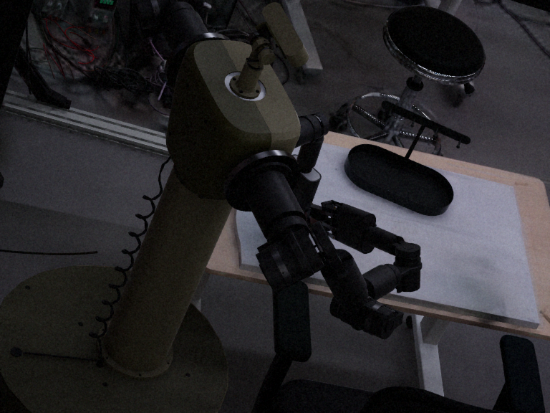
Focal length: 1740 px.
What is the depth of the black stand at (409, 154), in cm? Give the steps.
Physical size ≈ 23.1 cm
Endpoints: (389, 200), (426, 118)
Apparent size = sqrt((426 - 389)^2 + (200 - 118)^2) = 90 px
Distance = focal length * physical size / apparent size = 1740 * 23.1 / 90 = 446.6 cm
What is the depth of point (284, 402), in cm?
413.7
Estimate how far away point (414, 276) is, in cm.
398.2
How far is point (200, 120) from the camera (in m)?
3.63
